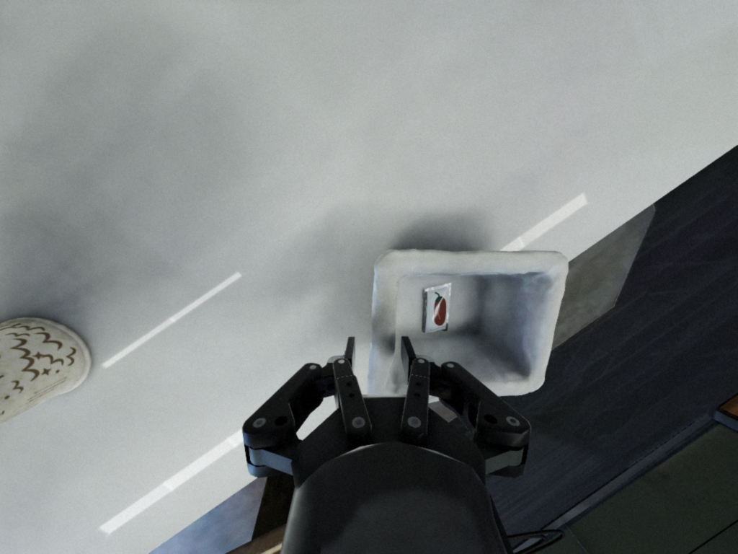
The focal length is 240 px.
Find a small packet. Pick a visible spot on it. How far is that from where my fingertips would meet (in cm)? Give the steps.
Where the fingertips would meet: pixel (378, 347), depth ≈ 21.2 cm
Small packet: pixel (440, 296), depth ≈ 28.6 cm
Forward = object depth - fingertip depth = 28.6 - 21.2 = 7.4 cm
Right of the fingertips ≈ 7.9 cm
Down from the fingertips ≈ -3.8 cm
Straight-line distance = √(forward² + right² + down²) = √(7.4² + 7.9² + (-3.8)²) = 11.5 cm
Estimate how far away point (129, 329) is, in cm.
25.3
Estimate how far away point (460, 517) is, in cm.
6.1
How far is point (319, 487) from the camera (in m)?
0.071
